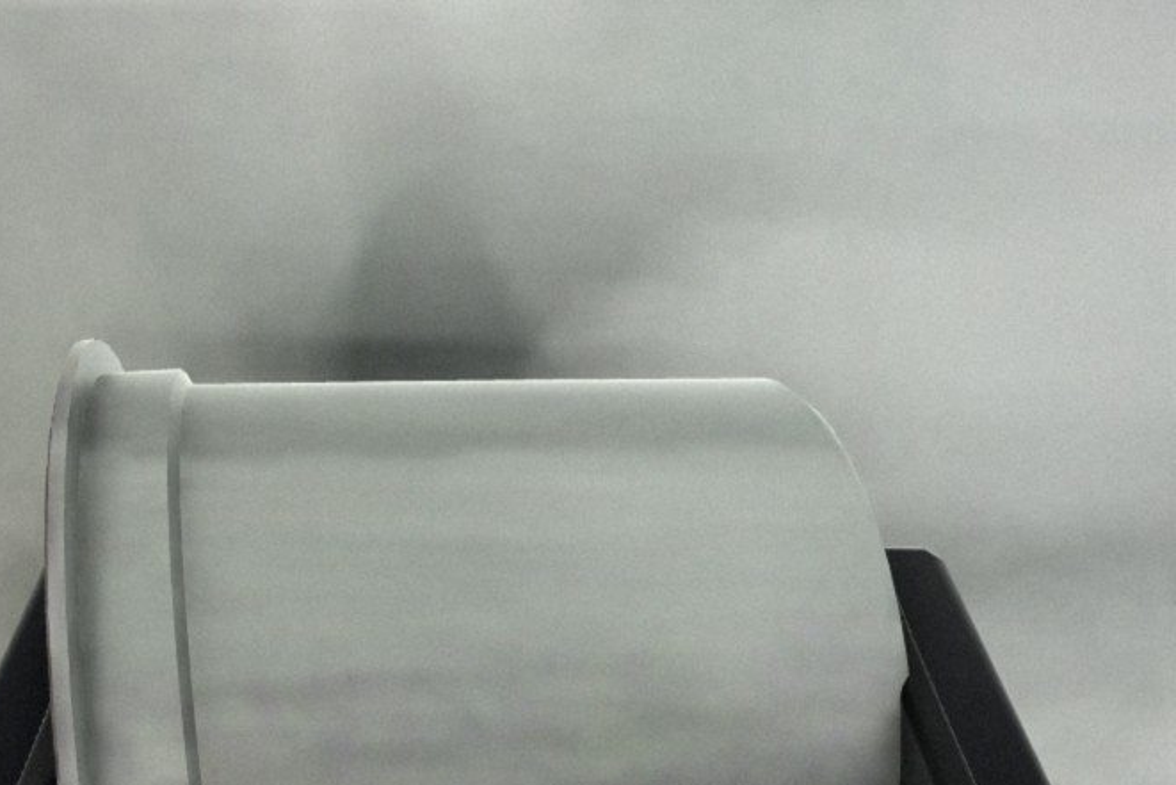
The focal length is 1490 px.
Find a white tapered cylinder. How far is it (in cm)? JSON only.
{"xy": [474, 664], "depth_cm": 7.6}
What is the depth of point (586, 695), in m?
0.077
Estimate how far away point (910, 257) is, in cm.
15.1
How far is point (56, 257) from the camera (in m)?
0.150
